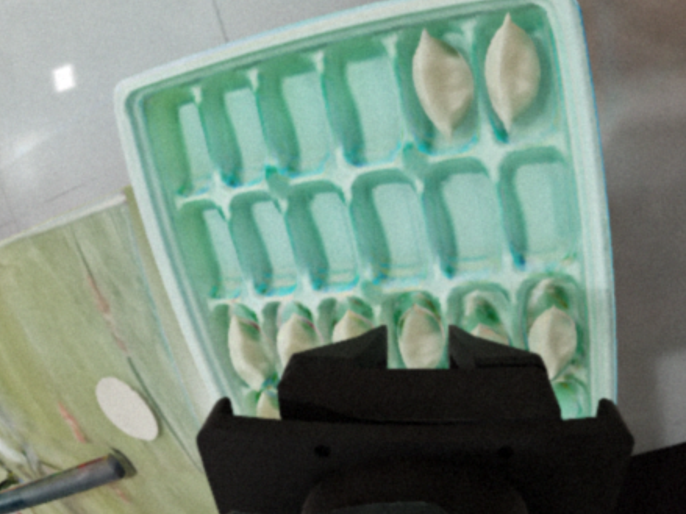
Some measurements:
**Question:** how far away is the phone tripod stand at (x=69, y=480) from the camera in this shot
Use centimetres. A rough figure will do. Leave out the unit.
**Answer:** 44

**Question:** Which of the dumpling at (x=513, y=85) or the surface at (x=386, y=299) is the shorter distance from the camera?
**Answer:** dumpling at (x=513, y=85)

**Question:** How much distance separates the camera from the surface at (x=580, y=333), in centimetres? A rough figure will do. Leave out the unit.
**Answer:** 25

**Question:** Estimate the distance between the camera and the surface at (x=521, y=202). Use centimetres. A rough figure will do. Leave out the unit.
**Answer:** 23

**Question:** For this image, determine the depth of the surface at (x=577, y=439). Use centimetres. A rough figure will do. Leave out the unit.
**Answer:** 10

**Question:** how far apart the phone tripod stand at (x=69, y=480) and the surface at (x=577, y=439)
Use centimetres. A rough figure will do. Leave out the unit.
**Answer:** 50

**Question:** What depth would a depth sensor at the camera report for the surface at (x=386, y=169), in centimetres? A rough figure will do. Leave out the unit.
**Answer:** 24

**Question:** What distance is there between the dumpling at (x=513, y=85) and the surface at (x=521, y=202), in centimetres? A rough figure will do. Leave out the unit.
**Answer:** 6

